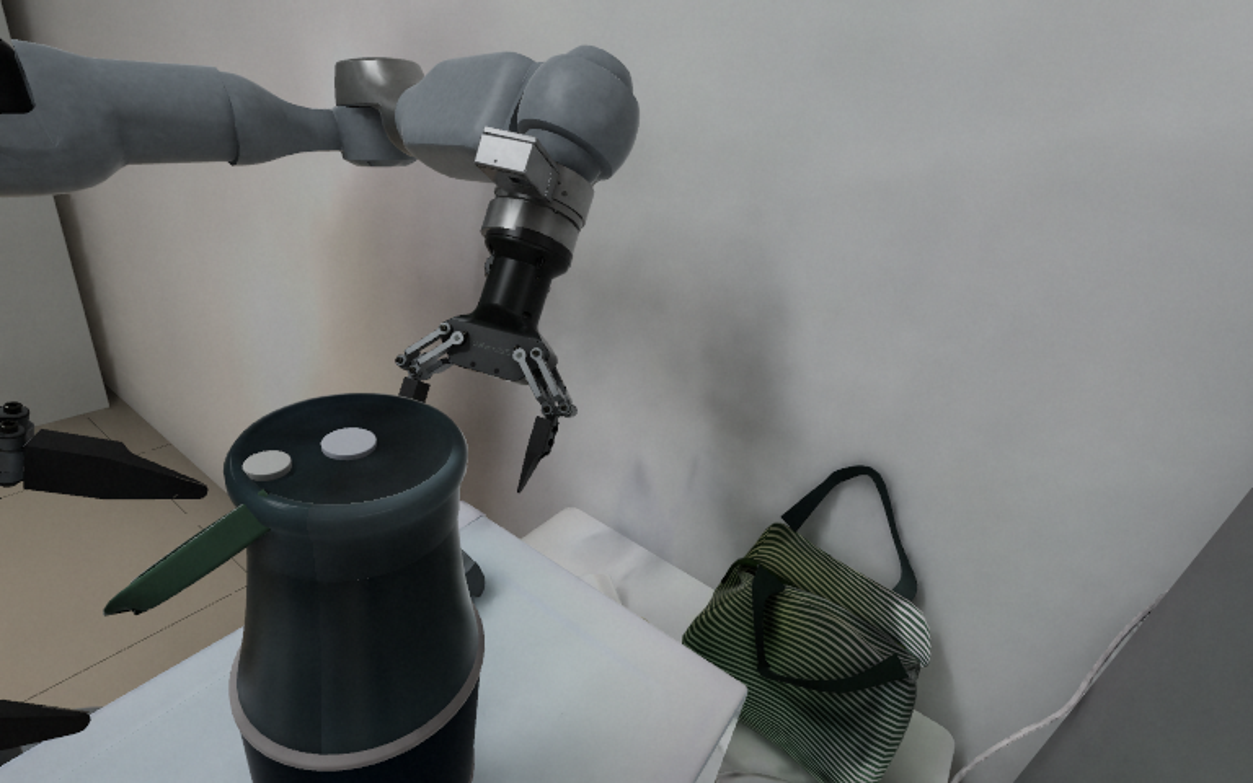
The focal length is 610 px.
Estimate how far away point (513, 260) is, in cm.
45.8
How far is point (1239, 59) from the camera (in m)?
0.453
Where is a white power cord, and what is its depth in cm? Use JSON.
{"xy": [1053, 718], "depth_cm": 52.0}
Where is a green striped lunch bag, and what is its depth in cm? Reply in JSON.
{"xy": [832, 671], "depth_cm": 61.4}
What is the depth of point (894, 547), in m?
0.717
